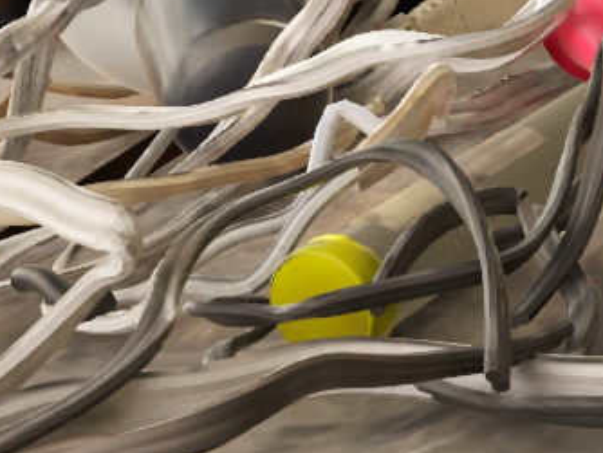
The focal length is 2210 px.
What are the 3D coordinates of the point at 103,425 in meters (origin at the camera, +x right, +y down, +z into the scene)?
(-0.025, 0.025, 0.283)

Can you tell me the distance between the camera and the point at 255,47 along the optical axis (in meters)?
0.47

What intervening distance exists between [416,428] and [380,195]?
0.478ft

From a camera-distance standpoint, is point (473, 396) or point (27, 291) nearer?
point (473, 396)

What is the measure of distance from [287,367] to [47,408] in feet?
0.14

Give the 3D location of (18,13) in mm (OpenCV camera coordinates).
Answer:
(-97, -73, 759)

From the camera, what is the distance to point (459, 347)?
28.7 centimetres

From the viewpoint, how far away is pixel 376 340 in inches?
11.83

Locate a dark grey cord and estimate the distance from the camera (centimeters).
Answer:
[461,197], 30.9 centimeters

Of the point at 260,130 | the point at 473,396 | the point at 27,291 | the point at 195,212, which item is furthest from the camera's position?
the point at 260,130

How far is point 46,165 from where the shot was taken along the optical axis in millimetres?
533

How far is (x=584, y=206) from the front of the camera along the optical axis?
32.6 cm

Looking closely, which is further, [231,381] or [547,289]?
[547,289]

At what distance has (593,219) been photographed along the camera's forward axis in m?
0.33

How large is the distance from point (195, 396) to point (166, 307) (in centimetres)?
1.5

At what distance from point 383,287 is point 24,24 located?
180 millimetres

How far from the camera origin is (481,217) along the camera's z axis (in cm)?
30.3

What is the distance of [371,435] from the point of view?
30.4 centimetres
